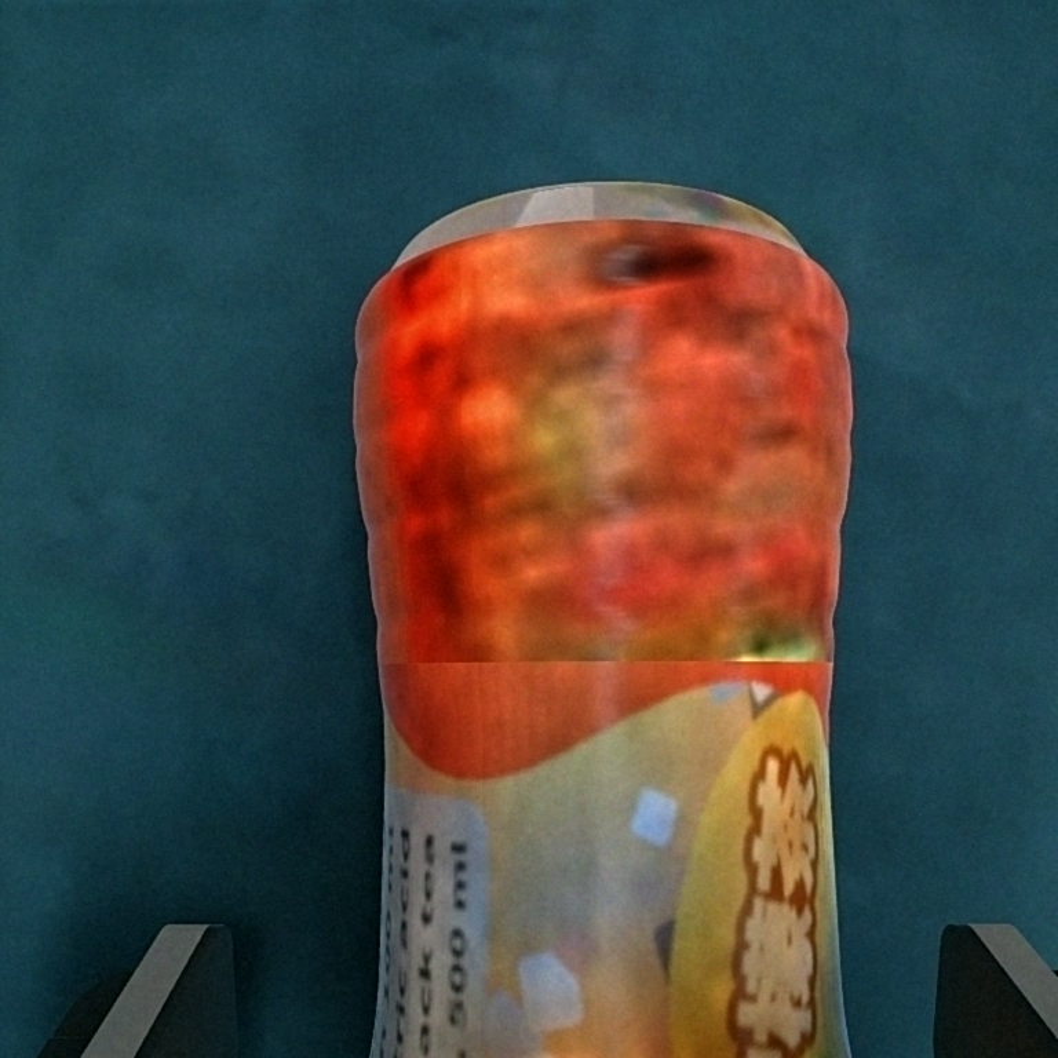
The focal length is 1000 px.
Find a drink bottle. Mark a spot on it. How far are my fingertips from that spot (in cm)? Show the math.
Where the fingertips would meet: pixel (583, 962), depth ≈ 12.7 cm
Drink bottle: pixel (660, 590), depth ≈ 10.4 cm
Forward = object depth - fingertip depth = 10.4 - 12.7 = -2.3 cm
Right of the fingertips ≈ 0.7 cm
Down from the fingertips ≈ -4.9 cm
Distance = √(forward² + right² + down²) = √((-2.3)² + 0.7² + (-4.9)²) = 5.5 cm
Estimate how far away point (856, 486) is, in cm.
18.2
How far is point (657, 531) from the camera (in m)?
0.104
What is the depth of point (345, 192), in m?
0.167
